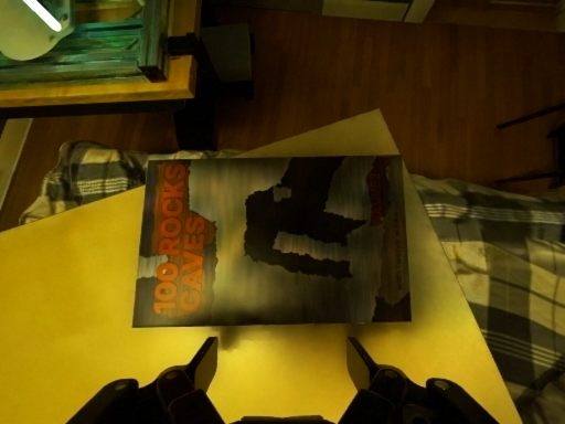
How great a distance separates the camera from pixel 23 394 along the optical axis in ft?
0.471

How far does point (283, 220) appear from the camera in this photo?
13.0 cm

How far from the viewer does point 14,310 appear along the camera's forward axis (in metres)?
0.152

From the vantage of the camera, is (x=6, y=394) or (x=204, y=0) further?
(x=204, y=0)

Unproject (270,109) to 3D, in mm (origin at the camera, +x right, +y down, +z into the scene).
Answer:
(-78, -688, 1363)

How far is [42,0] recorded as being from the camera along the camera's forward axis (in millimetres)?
368

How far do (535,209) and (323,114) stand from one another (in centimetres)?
109.0

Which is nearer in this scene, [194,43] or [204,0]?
[194,43]

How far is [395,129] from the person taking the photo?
4.259 ft

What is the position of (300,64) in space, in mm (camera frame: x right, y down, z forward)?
(127, -1027, 1410)

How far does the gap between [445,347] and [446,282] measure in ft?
0.148

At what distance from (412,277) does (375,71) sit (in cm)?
167.1

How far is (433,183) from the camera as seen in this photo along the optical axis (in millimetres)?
584

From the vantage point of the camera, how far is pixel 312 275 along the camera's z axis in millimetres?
125

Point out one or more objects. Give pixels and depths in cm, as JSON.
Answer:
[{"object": "book", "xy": [243, 225], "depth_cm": 12.9}]

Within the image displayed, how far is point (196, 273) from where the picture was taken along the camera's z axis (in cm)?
12.6

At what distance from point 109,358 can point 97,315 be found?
32 millimetres

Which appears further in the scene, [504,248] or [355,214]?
[504,248]
